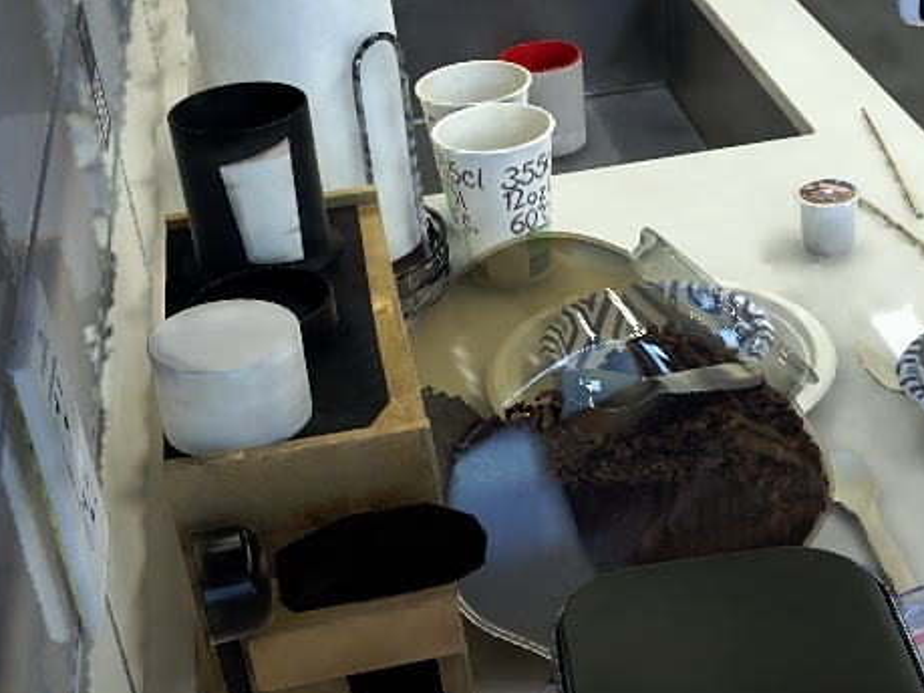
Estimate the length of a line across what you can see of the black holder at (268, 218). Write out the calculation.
Real span ≈ 6.8 cm
Edge pixels: (181, 188), (319, 173)
Apparent span = √((319 − 181)² + (188 − 173)²) = 139 px
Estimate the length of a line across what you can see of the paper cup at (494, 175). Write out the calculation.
Real span ≈ 7.7 cm
Edge pixels: (448, 190), (551, 158)
Apparent span = √((551 − 448)² + (190 − 158)²) = 108 px
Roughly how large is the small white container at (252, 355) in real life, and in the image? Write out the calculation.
Real span ≈ 6.3 cm
Edge pixels: (155, 387), (305, 362)
Apparent span = √((305 − 155)² + (387 − 362)²) = 152 px
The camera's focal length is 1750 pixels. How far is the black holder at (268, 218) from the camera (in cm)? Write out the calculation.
Depth = focal length × real span ÷ apparent span = 1750 × 6.8 ÷ 139 = 85.6 cm
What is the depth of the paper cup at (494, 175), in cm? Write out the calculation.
Depth = focal length × real span ÷ apparent span = 1750 × 7.7 ÷ 108 = 124.8 cm
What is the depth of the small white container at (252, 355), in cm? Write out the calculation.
Depth = focal length × real span ÷ apparent span = 1750 × 6.3 ÷ 152 = 72.5 cm
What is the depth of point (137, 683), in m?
0.75
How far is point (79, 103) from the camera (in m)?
0.90
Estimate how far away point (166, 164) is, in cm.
125.4
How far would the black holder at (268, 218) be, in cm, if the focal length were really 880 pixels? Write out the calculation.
Depth = focal length × real span ÷ apparent span = 880 × 6.8 ÷ 139 = 43.1 cm
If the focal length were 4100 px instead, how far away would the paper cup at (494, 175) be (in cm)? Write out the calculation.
Depth = focal length × real span ÷ apparent span = 4100 × 7.7 ÷ 108 = 292.3 cm
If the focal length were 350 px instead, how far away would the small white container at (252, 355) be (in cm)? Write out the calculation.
Depth = focal length × real span ÷ apparent span = 350 × 6.3 ÷ 152 = 14.5 cm
